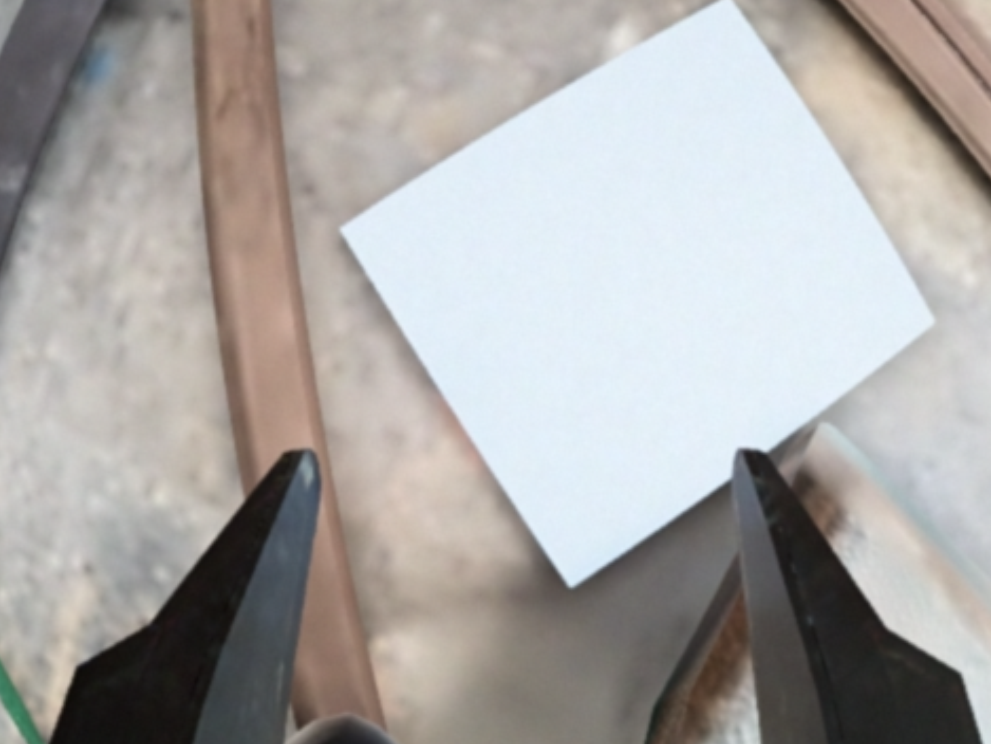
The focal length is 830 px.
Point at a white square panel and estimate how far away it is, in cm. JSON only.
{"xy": [689, 339], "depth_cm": 22.5}
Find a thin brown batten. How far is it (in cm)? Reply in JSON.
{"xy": [248, 119], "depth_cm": 23.2}
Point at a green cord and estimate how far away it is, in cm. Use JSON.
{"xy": [30, 734], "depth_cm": 22.6}
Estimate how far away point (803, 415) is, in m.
0.225
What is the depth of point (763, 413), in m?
0.225
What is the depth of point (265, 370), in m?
0.229
